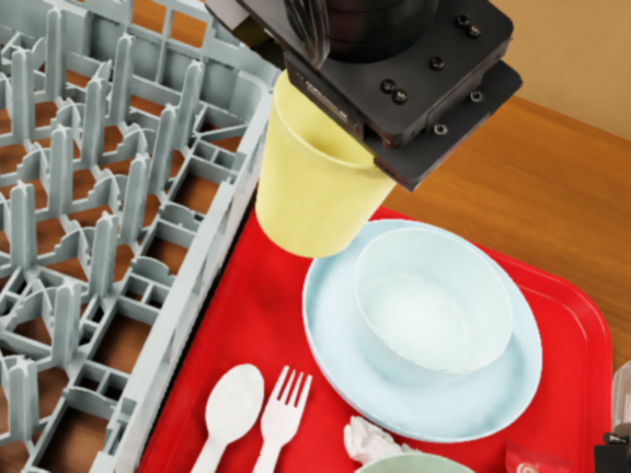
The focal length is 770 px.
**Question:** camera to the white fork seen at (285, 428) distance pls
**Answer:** Approximately 50.1cm.

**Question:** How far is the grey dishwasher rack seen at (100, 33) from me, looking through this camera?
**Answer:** Approximately 63.6cm.

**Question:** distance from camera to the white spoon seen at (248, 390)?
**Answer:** Approximately 50.7cm.

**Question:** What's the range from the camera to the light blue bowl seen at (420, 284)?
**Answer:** Approximately 60.1cm.

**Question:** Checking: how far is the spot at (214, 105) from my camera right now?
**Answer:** Approximately 66.8cm.

